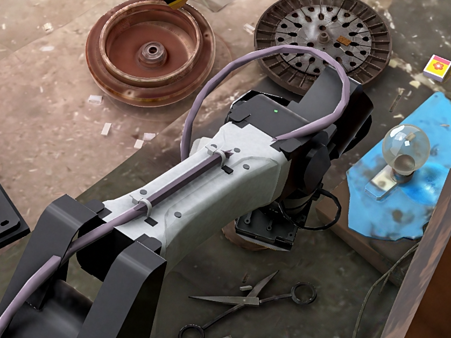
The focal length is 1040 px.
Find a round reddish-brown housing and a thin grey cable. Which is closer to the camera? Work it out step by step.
Round reddish-brown housing: at (153, 63), depth ~ 144.9 cm
Thin grey cable: at (361, 309), depth ~ 115.8 cm
Compare the depths: 115.8 < 144.9
Answer: thin grey cable
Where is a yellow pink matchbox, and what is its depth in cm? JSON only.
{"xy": [435, 69], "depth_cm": 141.2}
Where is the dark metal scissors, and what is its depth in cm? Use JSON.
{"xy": [254, 300], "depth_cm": 119.3}
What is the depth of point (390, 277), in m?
1.226
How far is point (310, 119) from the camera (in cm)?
92.6
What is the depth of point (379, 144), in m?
1.280
